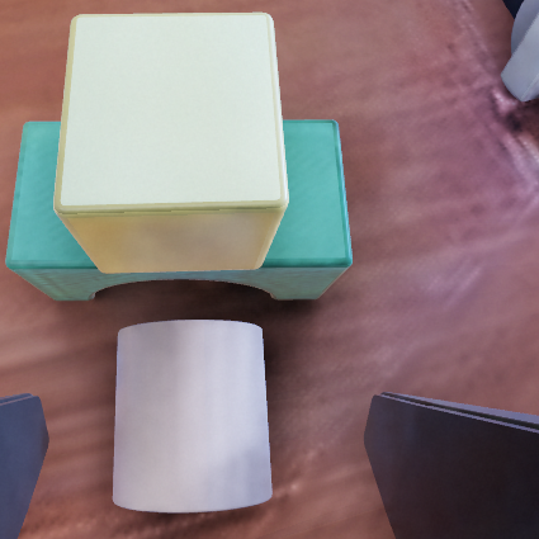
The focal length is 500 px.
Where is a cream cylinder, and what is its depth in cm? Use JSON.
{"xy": [162, 400], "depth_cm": 8.3}
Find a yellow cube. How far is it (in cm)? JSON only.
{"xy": [143, 197], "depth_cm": 6.1}
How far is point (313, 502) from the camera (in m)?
0.104
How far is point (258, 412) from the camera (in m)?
0.088
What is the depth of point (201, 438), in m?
0.081
